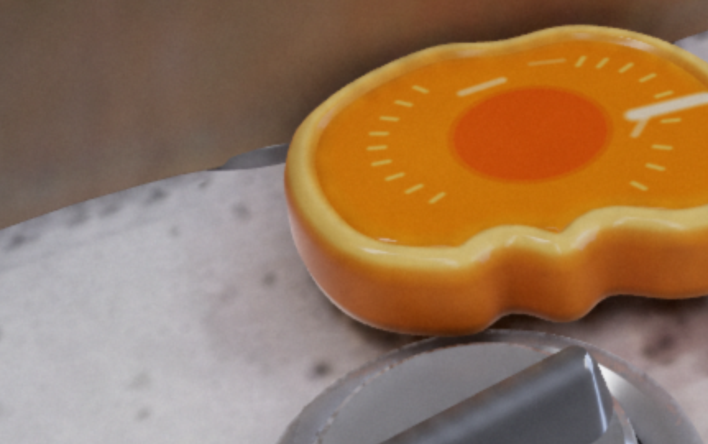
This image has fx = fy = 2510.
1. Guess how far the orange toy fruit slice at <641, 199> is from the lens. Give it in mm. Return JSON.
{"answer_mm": 302}
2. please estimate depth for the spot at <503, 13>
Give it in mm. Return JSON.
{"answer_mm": 335}
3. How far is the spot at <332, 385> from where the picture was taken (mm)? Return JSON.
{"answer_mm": 306}
